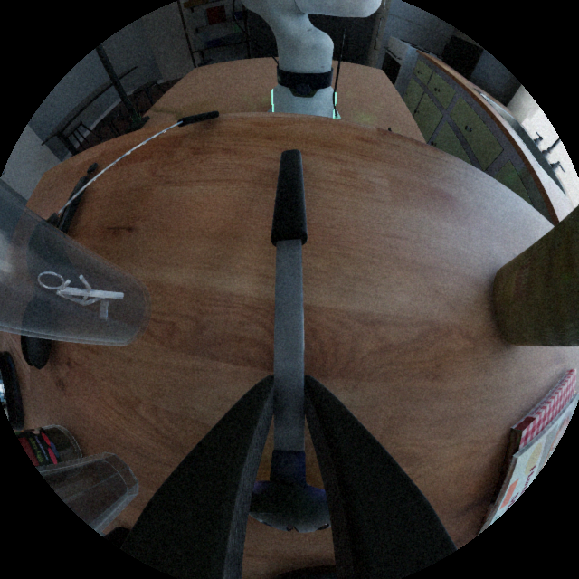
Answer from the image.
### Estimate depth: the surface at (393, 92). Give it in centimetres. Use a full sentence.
The camera sees the surface at (393, 92) at a depth of 48 cm.

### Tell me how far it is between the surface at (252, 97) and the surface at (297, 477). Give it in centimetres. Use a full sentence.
Between the surface at (252, 97) and the surface at (297, 477), the distance is 77 cm.

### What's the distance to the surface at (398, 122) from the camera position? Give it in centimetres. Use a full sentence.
The depth of the surface at (398, 122) is 42 cm.

